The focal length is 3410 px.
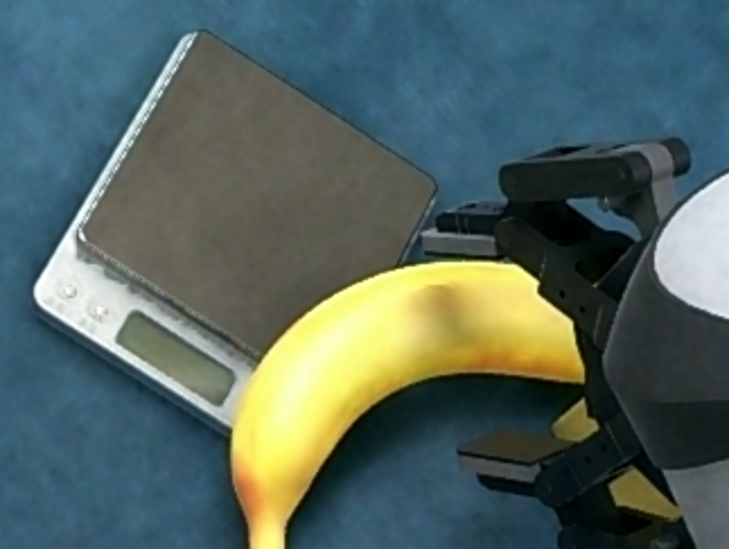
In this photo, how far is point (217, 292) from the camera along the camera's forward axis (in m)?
1.119

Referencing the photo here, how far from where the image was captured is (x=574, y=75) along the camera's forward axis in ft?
4.050

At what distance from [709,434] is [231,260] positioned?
37.2 centimetres

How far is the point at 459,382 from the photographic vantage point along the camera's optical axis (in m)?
1.163

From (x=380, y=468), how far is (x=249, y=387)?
7.1 cm

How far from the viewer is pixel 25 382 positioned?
109.7 cm

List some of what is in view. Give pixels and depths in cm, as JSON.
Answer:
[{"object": "yellow banana", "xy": [407, 335], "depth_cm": 110.1}, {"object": "digital scale", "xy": [206, 301], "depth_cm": 111.6}]

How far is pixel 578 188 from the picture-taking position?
101.3cm

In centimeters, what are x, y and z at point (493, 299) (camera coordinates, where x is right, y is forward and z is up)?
(4.2, 112.4, -0.8)

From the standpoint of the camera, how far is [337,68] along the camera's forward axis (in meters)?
1.195

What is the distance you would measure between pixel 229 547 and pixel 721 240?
0.353 m

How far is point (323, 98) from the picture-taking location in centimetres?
118.7

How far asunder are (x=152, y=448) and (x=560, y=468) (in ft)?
0.457

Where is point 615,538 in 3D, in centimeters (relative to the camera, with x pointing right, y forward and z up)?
(7.6, 104.7, -8.1)

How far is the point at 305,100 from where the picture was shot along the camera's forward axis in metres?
1.163
